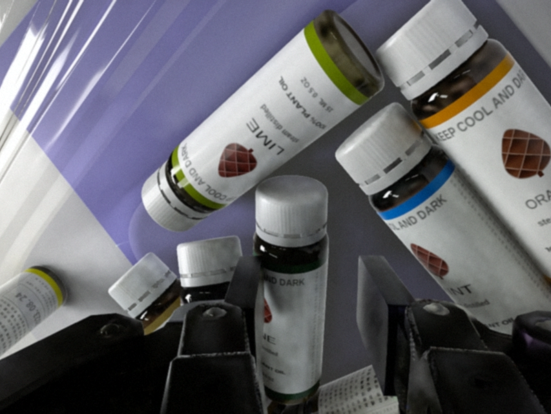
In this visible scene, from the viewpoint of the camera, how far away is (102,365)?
7.1 centimetres

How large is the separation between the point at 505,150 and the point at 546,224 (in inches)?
0.80

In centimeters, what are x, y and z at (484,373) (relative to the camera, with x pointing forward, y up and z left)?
(5.5, -2.1, -2.7)

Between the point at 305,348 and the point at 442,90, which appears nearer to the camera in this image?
the point at 442,90

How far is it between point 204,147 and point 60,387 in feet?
0.23

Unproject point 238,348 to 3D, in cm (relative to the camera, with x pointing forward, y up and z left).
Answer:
(6.9, -2.3, 0.6)

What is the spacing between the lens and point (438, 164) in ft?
0.34

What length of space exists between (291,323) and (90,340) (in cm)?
7.1

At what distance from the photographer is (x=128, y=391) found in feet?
0.24

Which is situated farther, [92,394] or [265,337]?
[265,337]

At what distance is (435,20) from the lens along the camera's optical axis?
0.287ft

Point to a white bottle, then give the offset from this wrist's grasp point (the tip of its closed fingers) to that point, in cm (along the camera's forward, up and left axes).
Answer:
(549,210), offset (-3.6, 2.3, -5.0)

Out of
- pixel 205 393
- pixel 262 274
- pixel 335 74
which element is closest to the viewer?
pixel 205 393

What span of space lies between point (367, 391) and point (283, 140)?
0.09 meters

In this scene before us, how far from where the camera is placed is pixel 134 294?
15.2 cm

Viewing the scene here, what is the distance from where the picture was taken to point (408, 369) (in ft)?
0.27

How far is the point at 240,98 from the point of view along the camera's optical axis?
110 millimetres

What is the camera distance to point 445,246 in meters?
0.10
